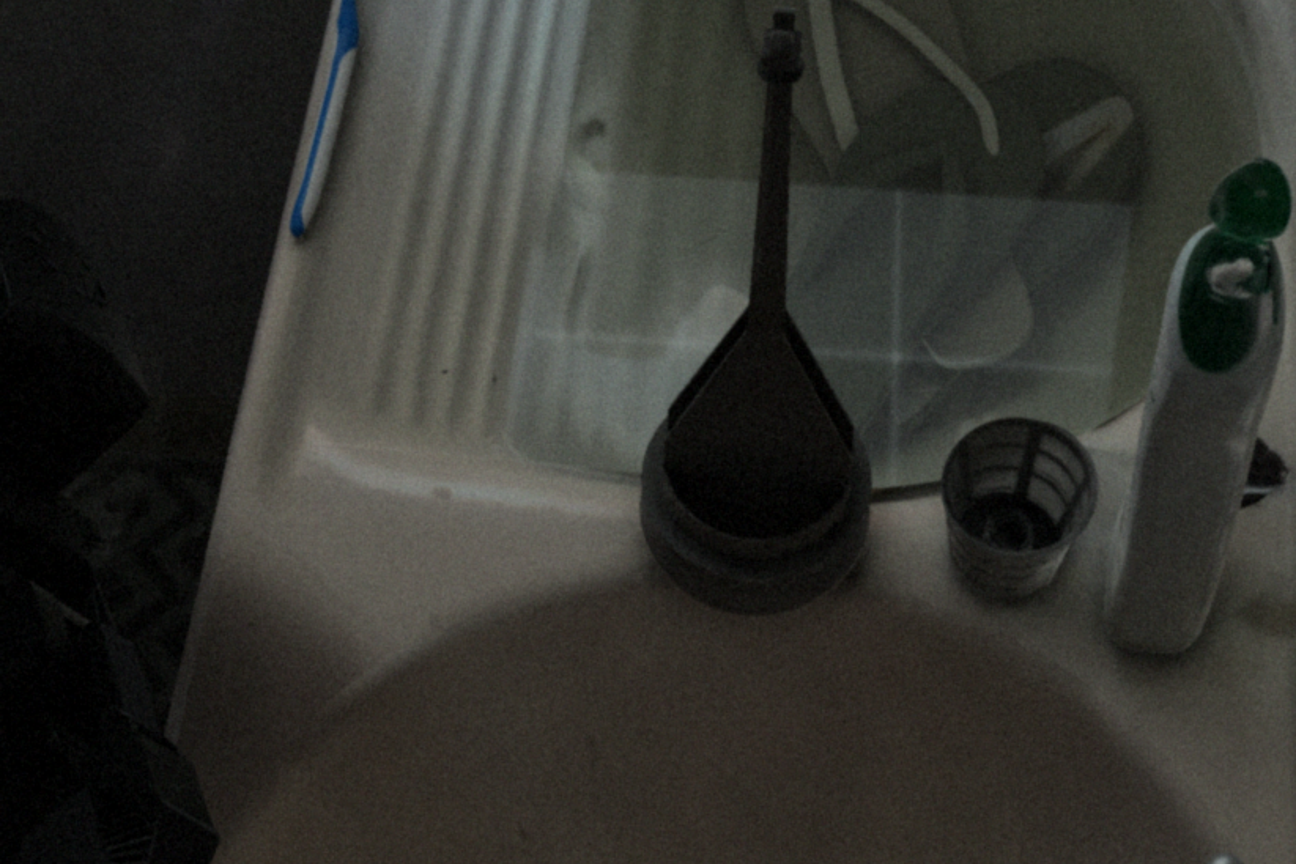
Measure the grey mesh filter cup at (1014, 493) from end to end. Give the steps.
True span ≈ 7.7 cm
Edge pixels: (962, 577), (1057, 426)
Apparent span = sqrt((1057 - 962)^2 + (577 - 426)^2) = 178 px
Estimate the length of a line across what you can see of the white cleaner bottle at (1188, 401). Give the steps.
True span ≈ 4.5 cm
Edge pixels: (1148, 392), (1262, 418)
Apparent span = sqrt((1262 - 1148)^2 + (418 - 392)^2) = 117 px
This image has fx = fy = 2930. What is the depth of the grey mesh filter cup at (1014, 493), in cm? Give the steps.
Depth = focal length * true span / apparent span = 2930 * 7.7 / 178 = 126.7 cm
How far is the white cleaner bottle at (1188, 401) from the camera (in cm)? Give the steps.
Depth = focal length * true span / apparent span = 2930 * 4.5 / 117 = 112.7 cm
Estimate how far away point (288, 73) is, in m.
1.96
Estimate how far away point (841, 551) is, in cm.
122.9
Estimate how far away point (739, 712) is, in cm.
129.6
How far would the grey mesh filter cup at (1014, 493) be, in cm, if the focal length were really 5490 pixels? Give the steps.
Depth = focal length * true span / apparent span = 5490 * 7.7 / 178 = 237.5 cm
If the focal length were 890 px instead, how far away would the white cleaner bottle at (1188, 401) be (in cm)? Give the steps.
Depth = focal length * true span / apparent span = 890 * 4.5 / 117 = 34.2 cm
